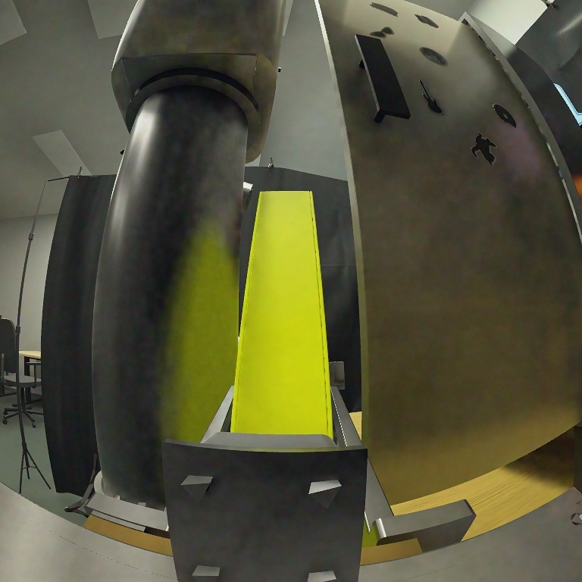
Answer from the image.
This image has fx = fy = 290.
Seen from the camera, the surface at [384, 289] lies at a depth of 20.2cm.
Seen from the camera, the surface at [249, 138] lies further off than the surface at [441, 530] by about 27.6cm.
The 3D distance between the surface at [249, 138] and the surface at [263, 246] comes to 22.7cm.
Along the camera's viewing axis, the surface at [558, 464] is 28.7cm out.
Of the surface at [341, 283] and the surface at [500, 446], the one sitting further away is the surface at [341, 283].
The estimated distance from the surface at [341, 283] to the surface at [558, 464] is 129.2cm.
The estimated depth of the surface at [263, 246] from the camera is 16.9cm.
